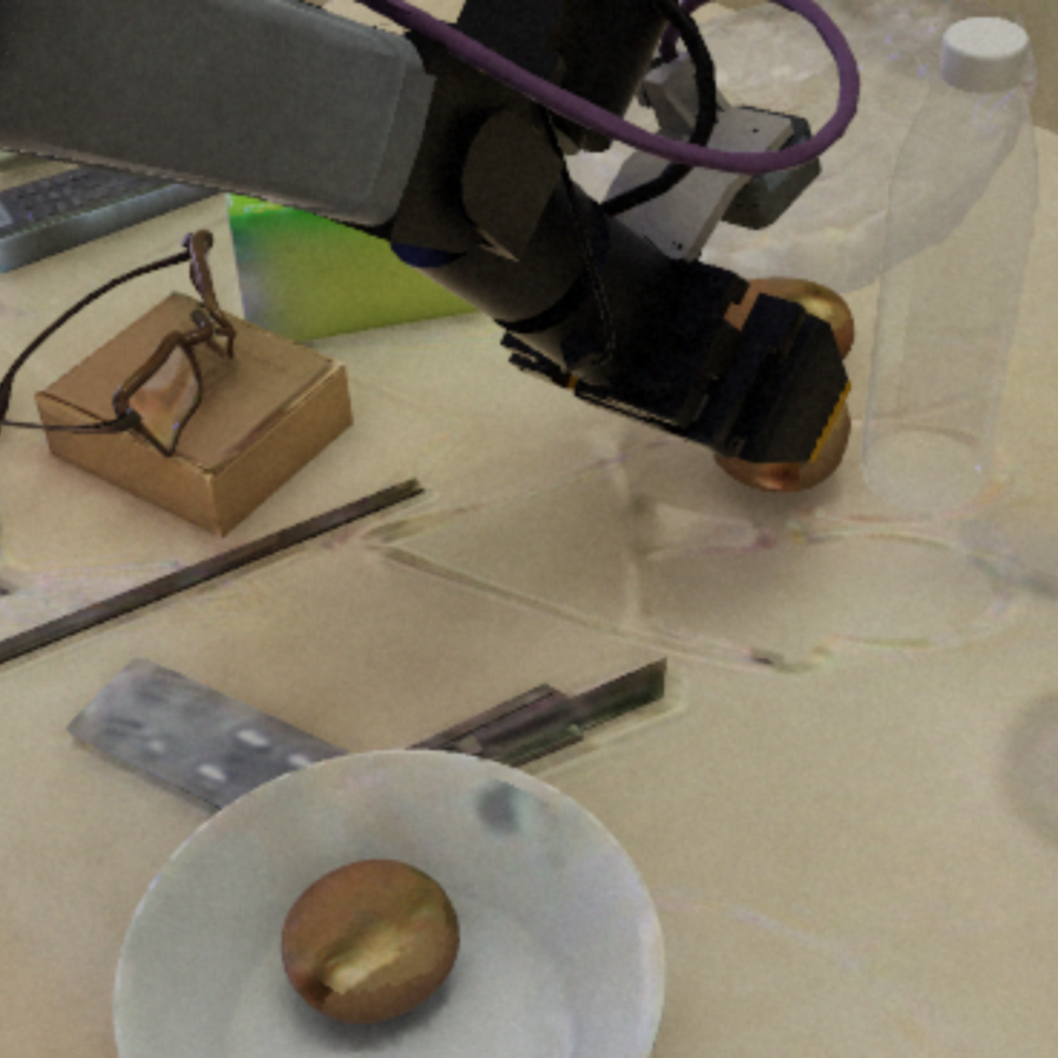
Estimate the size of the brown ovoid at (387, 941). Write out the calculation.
Real span ≈ 5.9 cm
Edges: (281, 941), (459, 941)
Apparent span = 459 − 281 = 178 px
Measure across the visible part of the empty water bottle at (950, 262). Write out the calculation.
Real span ≈ 5.3 cm
Edges: (883, 250), (1023, 276)
Apparent span = √((1023 − 883)² + (276 − 250)²) = 142 px
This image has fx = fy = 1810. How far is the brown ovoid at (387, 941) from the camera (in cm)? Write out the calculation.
Depth = focal length × real span ÷ apparent span = 1810 × 5.9 ÷ 178 = 60.0 cm
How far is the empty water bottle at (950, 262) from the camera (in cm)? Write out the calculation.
Depth = focal length × real span ÷ apparent span = 1810 × 5.3 ÷ 142 = 67.6 cm
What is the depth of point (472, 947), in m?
0.627
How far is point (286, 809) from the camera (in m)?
0.629
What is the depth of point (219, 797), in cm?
68.3
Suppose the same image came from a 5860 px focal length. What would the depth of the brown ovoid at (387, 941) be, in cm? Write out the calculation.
Depth = focal length × real span ÷ apparent span = 5860 × 5.9 ÷ 178 = 194.2 cm
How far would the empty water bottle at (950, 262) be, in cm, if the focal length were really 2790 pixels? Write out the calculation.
Depth = focal length × real span ÷ apparent span = 2790 × 5.3 ÷ 142 = 104.1 cm
